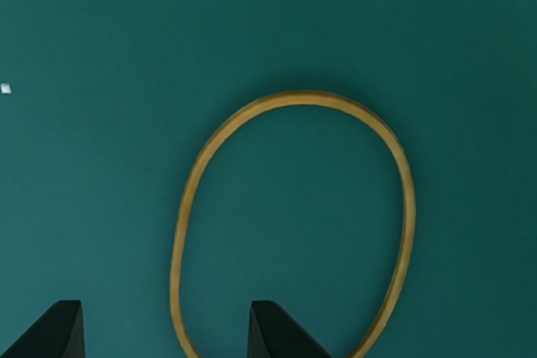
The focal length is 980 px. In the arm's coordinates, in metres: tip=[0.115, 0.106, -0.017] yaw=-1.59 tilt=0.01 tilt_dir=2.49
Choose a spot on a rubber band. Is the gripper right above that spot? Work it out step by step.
Rubber band: pixel (339, 103)
Spot straight below the gripper: (166, 235)
Offset right in the picture: about 0.022 m
Offset up in the picture: about 0.022 m
Picture right, in the arm's axes = (cos(yaw), sin(yaw)) = (cos(-1.59), sin(-1.59)) = (-0.019, -1.000)
Picture up, in the arm's axes = (-sin(yaw), cos(yaw)) = (1.000, -0.019)
Move = offset right * picture right + offset up * picture up = 0.022 * (-0.019, -1.000) + 0.022 * (1.000, -0.019) = (0.022, -0.022) m
Target = tip + move = (0.115, 0.106) + (0.022, -0.022) = (0.137, 0.084) m
Distance to move = sqrt(0.022^2 + (-0.022)^2) = 0.031 m
Lined up (within 0.02 m)? 0.031 >= 0.02, so no
